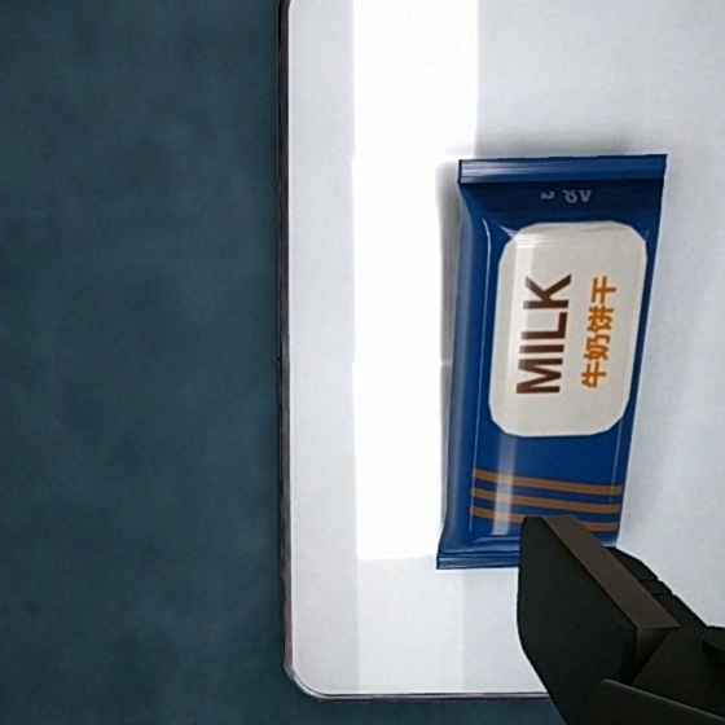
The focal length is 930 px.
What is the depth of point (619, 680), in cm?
10.7
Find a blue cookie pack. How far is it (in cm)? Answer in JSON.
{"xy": [579, 361], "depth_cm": 25.5}
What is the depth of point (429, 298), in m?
0.28
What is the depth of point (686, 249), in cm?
27.3
